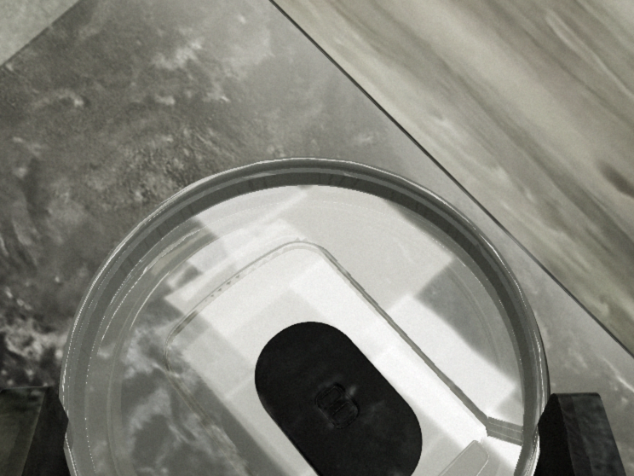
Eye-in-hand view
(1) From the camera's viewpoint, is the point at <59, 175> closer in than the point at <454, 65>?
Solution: yes
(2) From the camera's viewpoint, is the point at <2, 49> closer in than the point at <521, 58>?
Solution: yes
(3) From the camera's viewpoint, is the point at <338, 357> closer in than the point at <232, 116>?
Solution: yes
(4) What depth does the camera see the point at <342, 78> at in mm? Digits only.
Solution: 228
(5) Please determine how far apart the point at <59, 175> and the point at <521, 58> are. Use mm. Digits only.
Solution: 1053
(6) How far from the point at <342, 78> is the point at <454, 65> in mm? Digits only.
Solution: 976
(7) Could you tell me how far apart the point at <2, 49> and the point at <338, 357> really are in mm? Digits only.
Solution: 171
